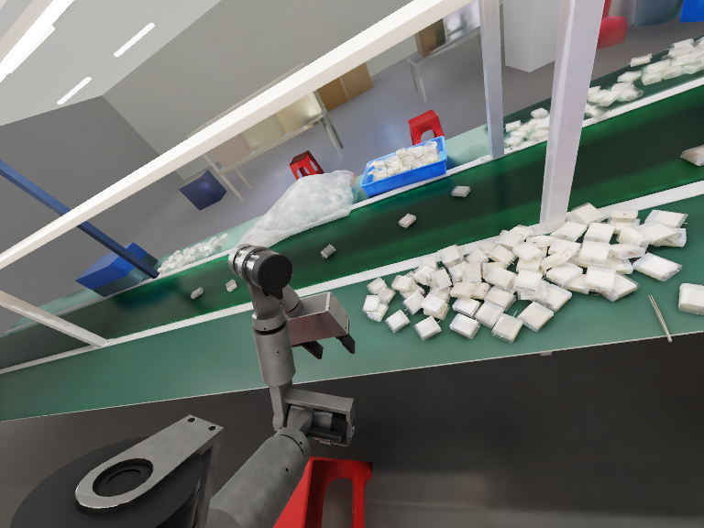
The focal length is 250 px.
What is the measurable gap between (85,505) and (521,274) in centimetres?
67.0

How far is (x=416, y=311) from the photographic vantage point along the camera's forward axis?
2.163 feet

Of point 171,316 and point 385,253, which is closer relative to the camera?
point 385,253

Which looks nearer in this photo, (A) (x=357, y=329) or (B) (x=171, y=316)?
(A) (x=357, y=329)

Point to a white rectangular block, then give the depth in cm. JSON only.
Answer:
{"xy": [473, 305], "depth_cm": 59.7}

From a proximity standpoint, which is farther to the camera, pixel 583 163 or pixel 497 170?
pixel 497 170

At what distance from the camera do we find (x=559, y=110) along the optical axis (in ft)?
1.54

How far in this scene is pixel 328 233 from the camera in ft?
3.71

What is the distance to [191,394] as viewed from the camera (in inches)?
32.45

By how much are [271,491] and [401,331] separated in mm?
446

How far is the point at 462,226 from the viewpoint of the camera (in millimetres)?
808

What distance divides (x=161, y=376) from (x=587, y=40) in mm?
1436

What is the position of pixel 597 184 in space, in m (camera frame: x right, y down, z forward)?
(0.670, -0.217, 0.697)

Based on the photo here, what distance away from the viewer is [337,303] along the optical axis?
18.83 inches

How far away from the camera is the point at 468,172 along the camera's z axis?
3.234ft

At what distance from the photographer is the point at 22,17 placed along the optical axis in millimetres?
812

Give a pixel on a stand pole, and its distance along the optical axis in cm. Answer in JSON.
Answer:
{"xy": [581, 30], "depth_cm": 38.9}

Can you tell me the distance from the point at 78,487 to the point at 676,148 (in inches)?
47.03

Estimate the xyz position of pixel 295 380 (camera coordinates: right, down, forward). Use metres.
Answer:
(-0.152, 0.316, 0.690)
